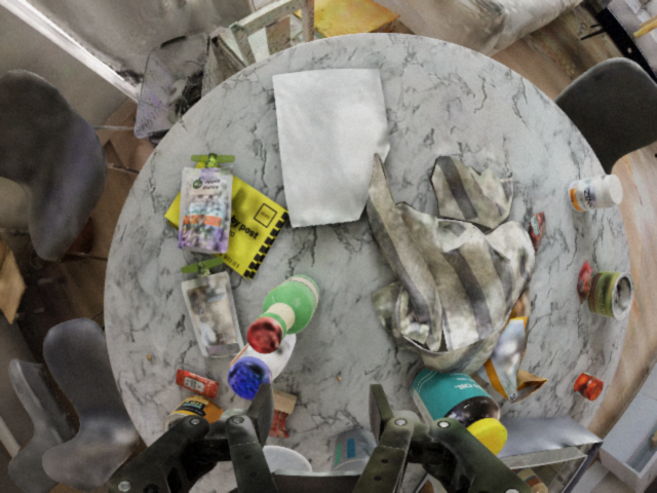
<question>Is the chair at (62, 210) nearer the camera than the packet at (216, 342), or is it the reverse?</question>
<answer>The packet.</answer>
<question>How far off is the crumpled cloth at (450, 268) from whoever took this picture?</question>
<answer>32.2 centimeters or so.</answer>
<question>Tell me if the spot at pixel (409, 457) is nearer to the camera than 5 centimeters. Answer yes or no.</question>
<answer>no</answer>
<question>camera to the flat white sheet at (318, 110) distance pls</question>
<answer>The camera is 34.5 centimeters from the flat white sheet at (318, 110).</answer>
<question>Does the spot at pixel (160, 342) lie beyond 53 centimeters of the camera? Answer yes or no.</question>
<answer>no</answer>
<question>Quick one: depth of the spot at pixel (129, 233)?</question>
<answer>Roughly 36.4 centimeters.</answer>
